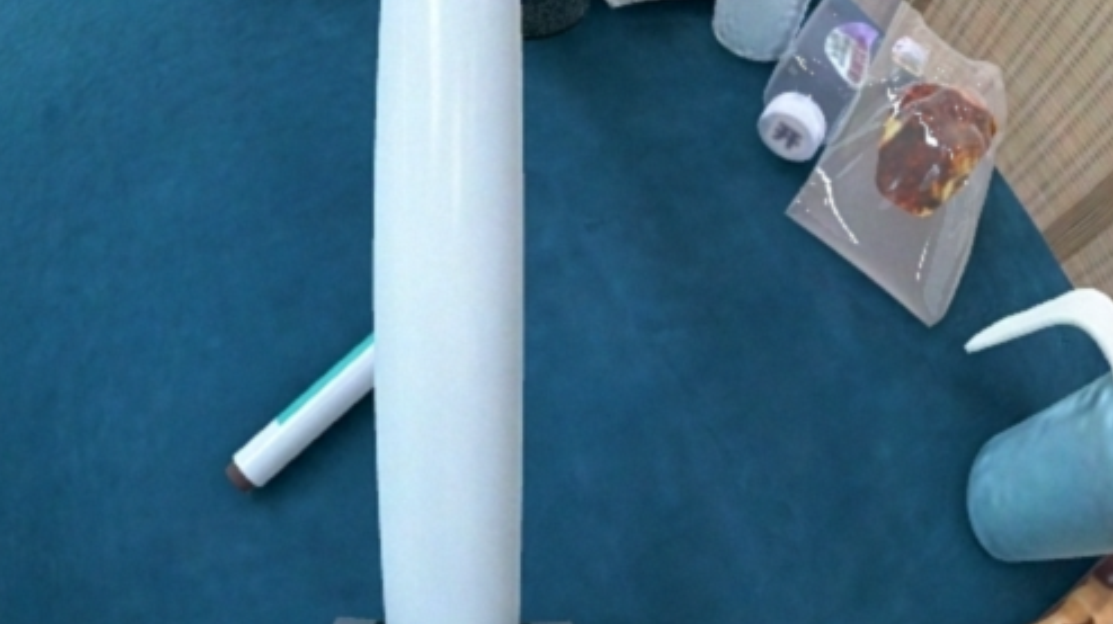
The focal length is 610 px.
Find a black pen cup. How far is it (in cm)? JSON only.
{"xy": [568, 5], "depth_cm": 31.9}
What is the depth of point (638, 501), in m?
0.22
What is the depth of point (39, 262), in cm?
28.2
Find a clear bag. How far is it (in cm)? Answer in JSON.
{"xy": [913, 97], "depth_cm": 23.6}
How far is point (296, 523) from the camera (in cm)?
22.3
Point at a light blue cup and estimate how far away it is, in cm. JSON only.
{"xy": [1062, 501], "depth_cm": 14.4}
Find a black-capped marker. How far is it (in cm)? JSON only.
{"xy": [444, 314], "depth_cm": 5.7}
